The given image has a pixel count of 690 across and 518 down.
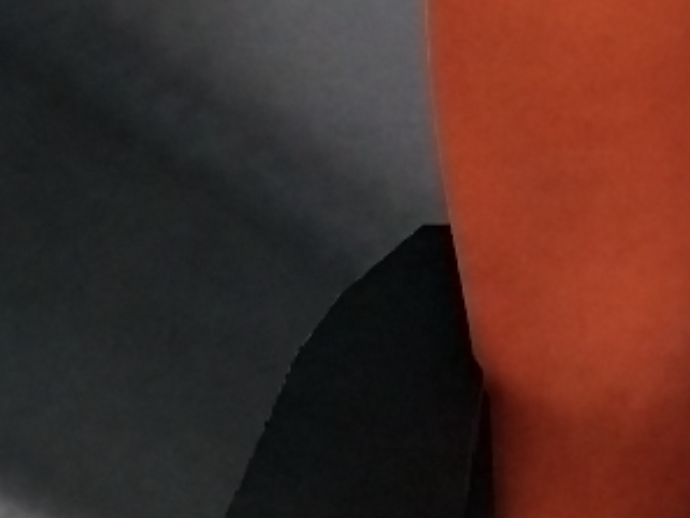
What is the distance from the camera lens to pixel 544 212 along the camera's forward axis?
9.0 centimetres

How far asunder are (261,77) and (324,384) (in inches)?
5.04

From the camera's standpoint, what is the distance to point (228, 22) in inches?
8.66

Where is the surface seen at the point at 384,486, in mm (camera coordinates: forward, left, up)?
(95, -2, -13)

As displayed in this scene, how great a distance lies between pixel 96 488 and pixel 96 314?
0.077ft

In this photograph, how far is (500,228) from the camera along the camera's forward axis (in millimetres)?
93

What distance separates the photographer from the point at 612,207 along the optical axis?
0.292ft

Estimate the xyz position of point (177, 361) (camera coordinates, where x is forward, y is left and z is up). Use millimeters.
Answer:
(207, 21, -13)

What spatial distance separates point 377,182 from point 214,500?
0.06m

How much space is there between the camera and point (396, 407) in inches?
3.94

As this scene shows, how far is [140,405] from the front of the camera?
20.0cm

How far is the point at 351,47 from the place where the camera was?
0.22 m

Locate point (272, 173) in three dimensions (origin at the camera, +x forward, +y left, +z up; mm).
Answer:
(232, 10, 12)

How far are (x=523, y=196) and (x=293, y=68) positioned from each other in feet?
0.45

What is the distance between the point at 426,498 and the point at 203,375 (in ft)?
0.38

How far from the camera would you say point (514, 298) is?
3.75 inches

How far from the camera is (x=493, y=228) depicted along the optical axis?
0.09 m
